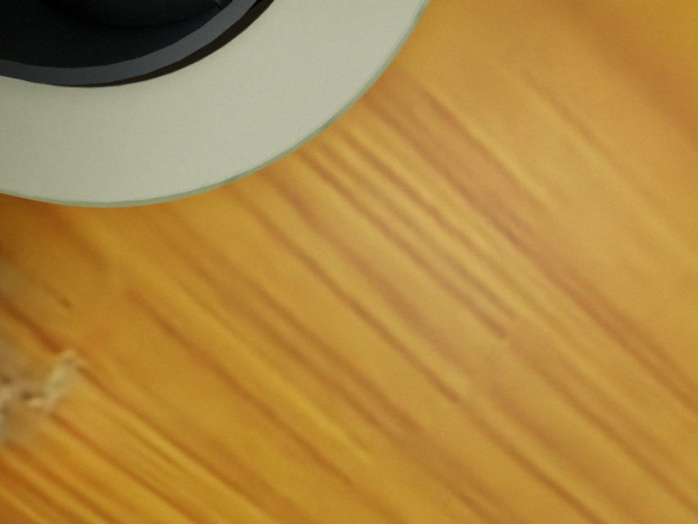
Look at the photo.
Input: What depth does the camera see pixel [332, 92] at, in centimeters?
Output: About 14.0 centimeters.
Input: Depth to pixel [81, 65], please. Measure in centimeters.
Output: The depth is 13.6 centimeters.
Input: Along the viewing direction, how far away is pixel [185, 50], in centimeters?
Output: Roughly 13.3 centimeters from the viewpoint.
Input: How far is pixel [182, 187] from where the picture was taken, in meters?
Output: Estimated at 0.145 meters.
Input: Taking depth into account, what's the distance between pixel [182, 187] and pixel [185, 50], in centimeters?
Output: Roughly 2.2 centimeters.
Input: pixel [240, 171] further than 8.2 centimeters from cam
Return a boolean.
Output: true
